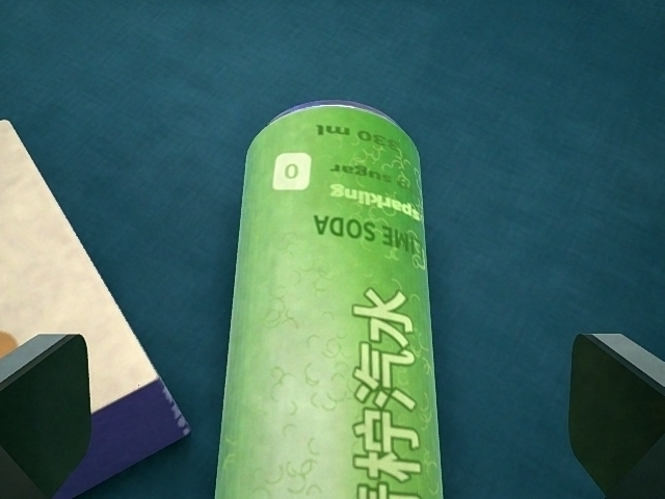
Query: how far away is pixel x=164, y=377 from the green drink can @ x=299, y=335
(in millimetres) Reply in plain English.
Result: Going straight from the green drink can @ x=299, y=335 to pixel x=164, y=377 covers 72mm.
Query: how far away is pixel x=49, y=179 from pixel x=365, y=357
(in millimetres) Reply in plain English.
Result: Going straight from pixel x=365, y=357 to pixel x=49, y=179 covers 156mm.
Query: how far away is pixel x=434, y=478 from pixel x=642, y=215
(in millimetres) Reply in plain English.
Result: Going straight from pixel x=642, y=215 to pixel x=434, y=478 covers 141mm.
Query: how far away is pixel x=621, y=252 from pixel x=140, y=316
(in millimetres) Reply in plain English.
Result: Going straight from pixel x=140, y=316 to pixel x=621, y=252 covers 167mm.
